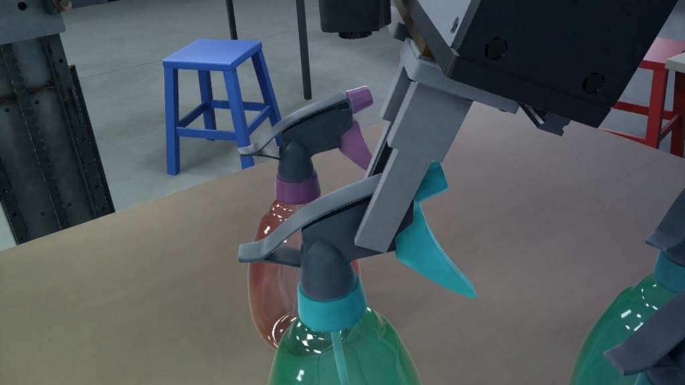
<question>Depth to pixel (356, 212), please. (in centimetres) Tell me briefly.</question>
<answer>24.7 centimetres or so.</answer>
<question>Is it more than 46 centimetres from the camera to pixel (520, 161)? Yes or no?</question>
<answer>yes</answer>
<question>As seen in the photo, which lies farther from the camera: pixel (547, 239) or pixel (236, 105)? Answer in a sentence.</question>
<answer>That would be pixel (236, 105).</answer>
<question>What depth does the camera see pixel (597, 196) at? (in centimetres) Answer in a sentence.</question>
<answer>It's 63.8 centimetres away.</answer>
